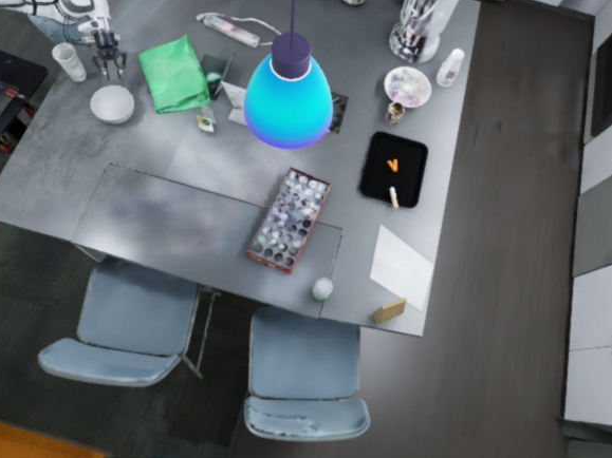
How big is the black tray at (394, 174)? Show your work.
Actual size ~ 25.5 cm
Edge pixels: (365, 164), (422, 178)
Size in the image = sqrt((422 - 365)**2 + (178 - 164)**2) = 59 px
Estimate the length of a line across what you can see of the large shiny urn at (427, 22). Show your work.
Actual size ~ 20.5 cm
Edge pixels: (400, 12), (443, 28)
Size in the image = sqrt((443 - 400)**2 + (28 - 12)**2) = 46 px
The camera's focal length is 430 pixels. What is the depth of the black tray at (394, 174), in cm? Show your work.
Distance = focal length * actual size / size in the image = 430 * 25.5 / 59 = 185.8 cm
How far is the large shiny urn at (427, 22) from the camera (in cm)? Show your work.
Distance = focal length * actual size / size in the image = 430 * 20.5 / 46 = 191.6 cm
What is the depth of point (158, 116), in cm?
188.2
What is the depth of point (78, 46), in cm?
196.1
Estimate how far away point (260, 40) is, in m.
2.061
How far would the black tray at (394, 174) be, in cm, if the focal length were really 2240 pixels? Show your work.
Distance = focal length * actual size / size in the image = 2240 * 25.5 / 59 = 968.1 cm
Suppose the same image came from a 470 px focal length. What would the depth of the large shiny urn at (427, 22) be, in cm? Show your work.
Distance = focal length * actual size / size in the image = 470 * 20.5 / 46 = 209.5 cm
